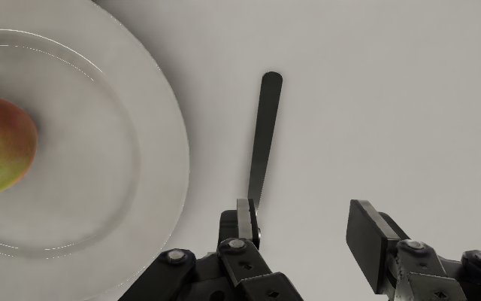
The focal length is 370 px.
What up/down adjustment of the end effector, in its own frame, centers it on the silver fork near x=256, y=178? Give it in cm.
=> You'd move 3.1 centimetres down.
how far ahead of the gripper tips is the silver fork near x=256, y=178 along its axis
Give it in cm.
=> Around 13.3 centimetres forward.
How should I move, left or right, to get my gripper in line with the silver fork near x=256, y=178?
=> The silver fork near x=256, y=178? left.
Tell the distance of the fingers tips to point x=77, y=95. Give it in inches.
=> Around 7.7 inches to point x=77, y=95.
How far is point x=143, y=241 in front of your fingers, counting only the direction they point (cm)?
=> Close to 11.4 centimetres.
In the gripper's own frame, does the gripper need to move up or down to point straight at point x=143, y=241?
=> The gripper should go down.
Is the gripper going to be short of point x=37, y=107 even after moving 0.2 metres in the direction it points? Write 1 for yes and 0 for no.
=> 0
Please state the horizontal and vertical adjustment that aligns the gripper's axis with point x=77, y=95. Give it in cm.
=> Move the gripper 14.5 centimetres left and 3.8 centimetres up.
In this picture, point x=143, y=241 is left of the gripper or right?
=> Pretty sure it's left.
